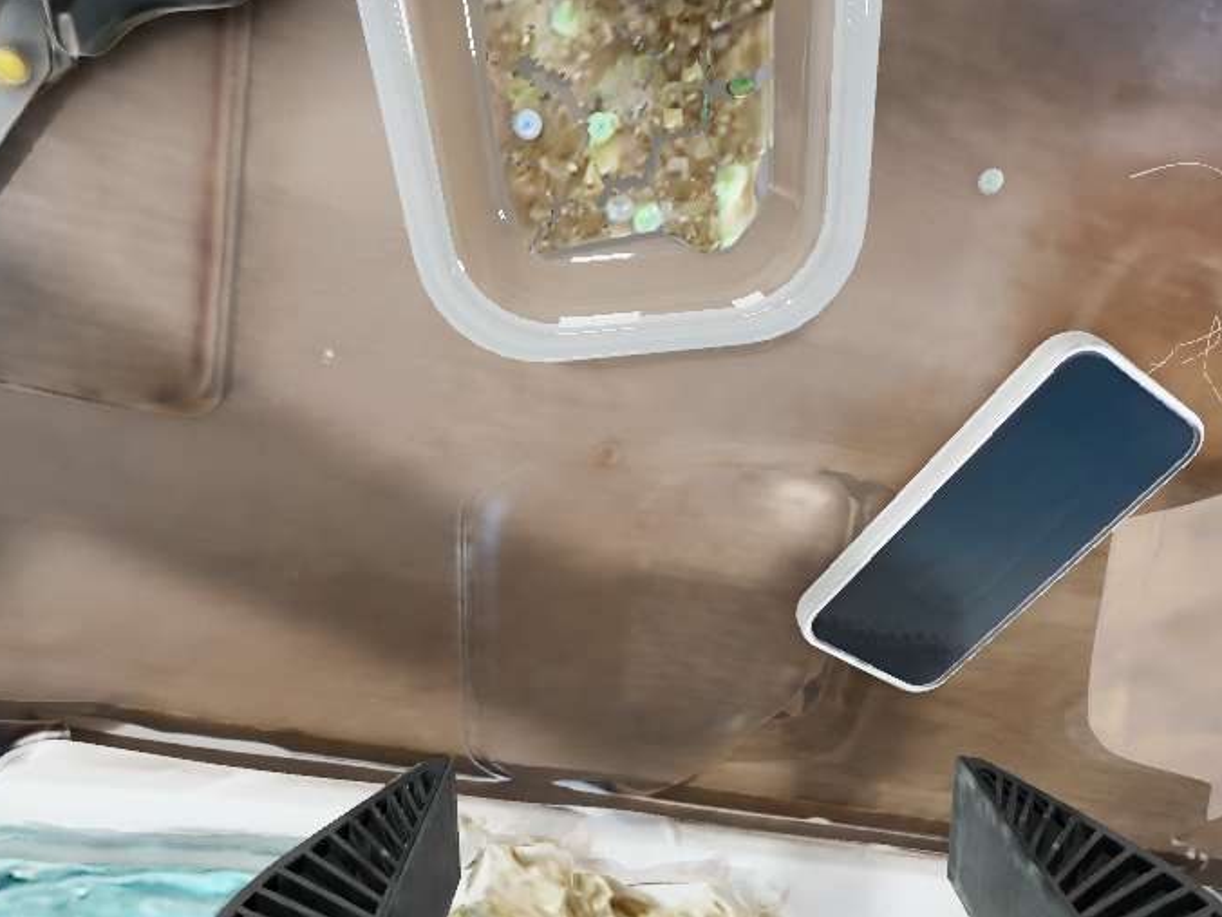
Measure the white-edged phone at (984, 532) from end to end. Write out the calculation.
Actual size ≈ 15.9 cm
Edges: (853, 664), (1144, 373)
Size in pixels = √((1144 − 853)² + (664 − 373)²) = 412 px
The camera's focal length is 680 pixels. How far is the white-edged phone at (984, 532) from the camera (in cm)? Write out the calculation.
Distance from the camera = focal length × actual size ÷ size in pixels = 680 × 15.9 ÷ 412 = 26.2 cm
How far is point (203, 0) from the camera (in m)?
0.173
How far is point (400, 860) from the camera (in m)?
0.107
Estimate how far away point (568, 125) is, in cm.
19.4
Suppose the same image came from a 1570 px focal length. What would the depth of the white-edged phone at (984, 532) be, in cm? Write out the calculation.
Distance from the camera = focal length × actual size ÷ size in pixels = 1570 × 15.9 ÷ 412 = 60.6 cm
